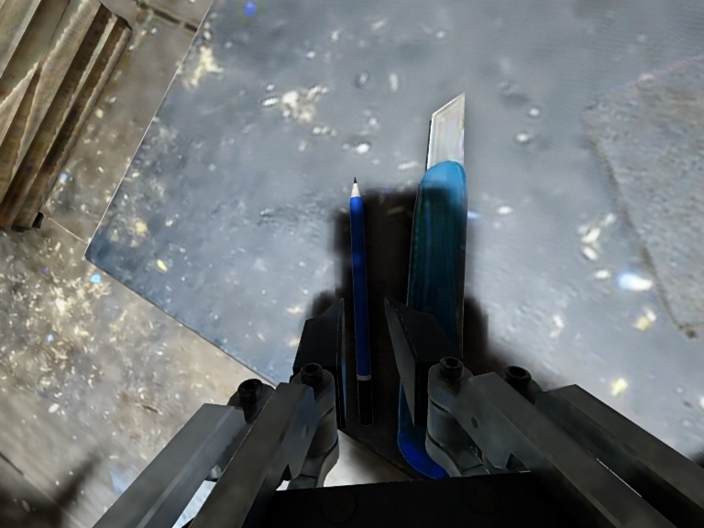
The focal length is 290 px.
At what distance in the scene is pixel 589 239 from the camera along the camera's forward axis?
0.15 metres

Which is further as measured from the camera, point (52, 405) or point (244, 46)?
point (52, 405)

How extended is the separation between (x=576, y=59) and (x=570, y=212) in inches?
3.20

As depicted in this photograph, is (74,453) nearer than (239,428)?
No

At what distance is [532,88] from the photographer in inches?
6.12

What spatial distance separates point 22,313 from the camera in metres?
0.23

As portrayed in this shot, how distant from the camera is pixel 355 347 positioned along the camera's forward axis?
16.2cm

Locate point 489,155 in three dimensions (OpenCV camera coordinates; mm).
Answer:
(74, -59, 157)

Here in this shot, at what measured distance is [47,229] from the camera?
23.2 centimetres

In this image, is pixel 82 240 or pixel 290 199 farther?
pixel 82 240

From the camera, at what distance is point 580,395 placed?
4.9 cm

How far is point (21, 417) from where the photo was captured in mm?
226

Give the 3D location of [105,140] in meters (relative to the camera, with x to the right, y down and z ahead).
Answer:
(-0.187, -0.094, 0.222)

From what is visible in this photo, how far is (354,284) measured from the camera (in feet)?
0.52

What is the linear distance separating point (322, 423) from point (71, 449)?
274 mm

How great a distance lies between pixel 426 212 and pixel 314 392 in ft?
0.36

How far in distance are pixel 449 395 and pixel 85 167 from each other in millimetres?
295
